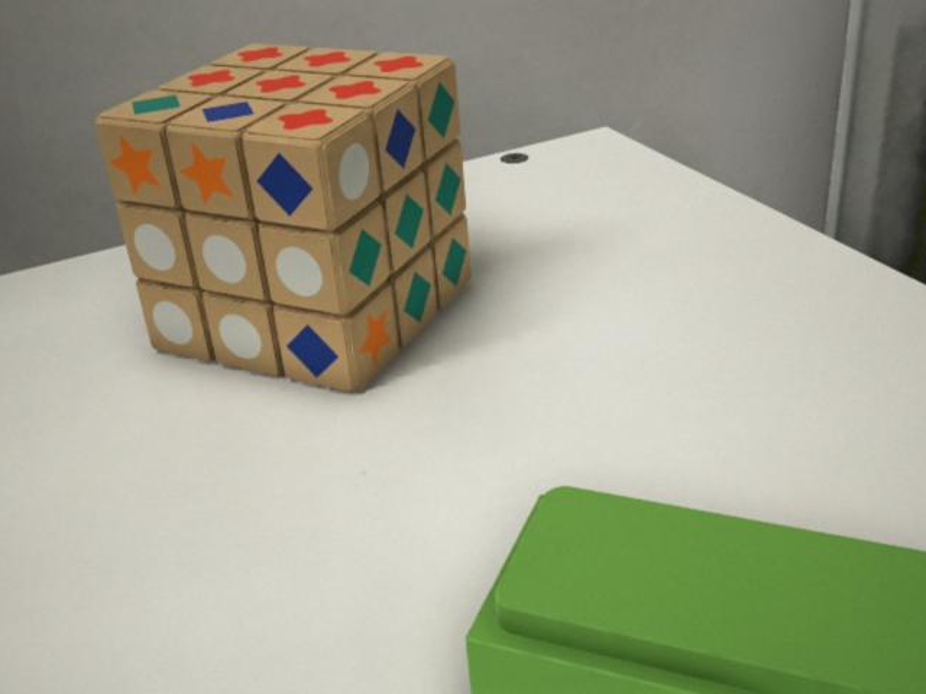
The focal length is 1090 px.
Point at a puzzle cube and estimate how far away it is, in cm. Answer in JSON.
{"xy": [245, 153], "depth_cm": 20.9}
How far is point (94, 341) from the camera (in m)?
0.26
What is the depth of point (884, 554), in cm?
14.2
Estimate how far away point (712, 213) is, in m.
0.29
